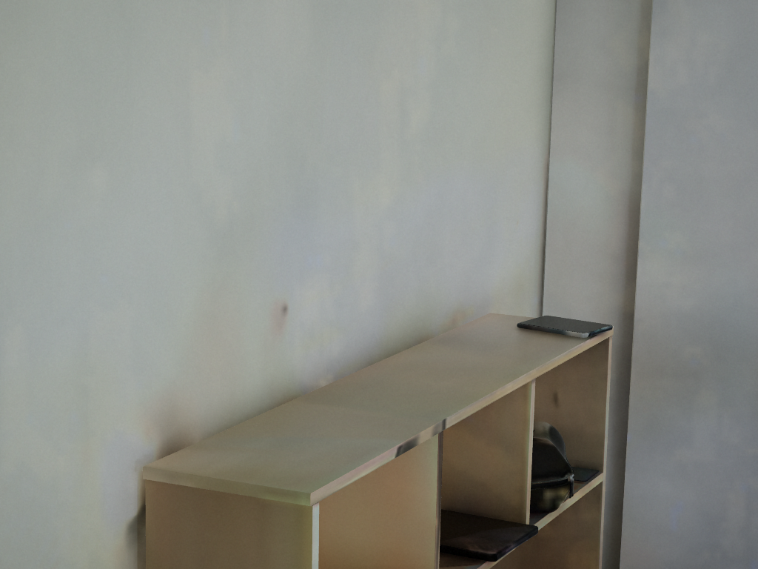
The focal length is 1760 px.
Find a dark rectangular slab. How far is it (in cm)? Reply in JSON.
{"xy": [566, 327], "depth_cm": 322.0}
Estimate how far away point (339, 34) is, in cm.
276.1
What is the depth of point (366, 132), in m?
2.89
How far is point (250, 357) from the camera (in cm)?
259.9
